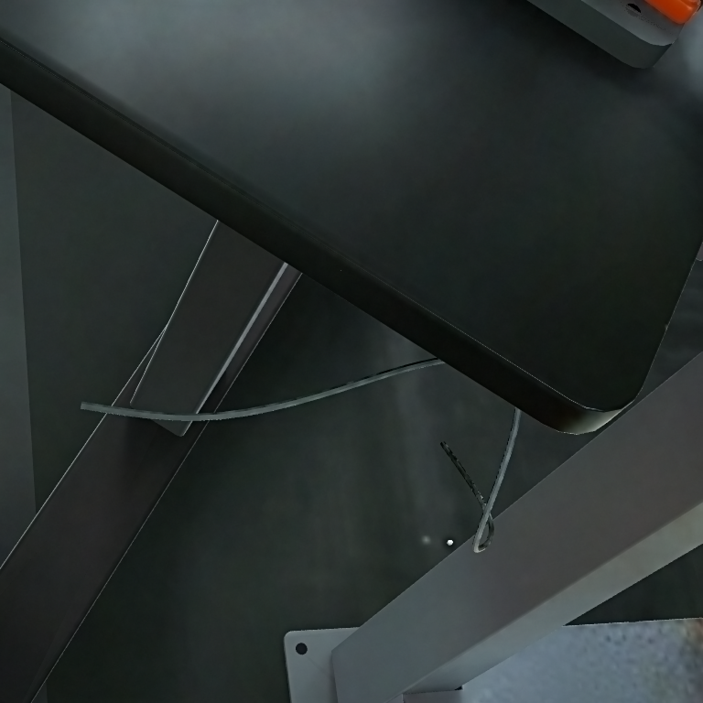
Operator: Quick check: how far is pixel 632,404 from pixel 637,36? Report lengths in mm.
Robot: 943 millimetres.
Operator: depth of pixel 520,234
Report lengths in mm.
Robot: 431 millimetres.
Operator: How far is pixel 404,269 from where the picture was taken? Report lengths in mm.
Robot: 410 millimetres.
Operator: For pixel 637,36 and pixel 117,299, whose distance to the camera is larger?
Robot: Pixel 117,299.
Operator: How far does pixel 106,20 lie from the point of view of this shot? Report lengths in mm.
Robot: 414 millimetres.
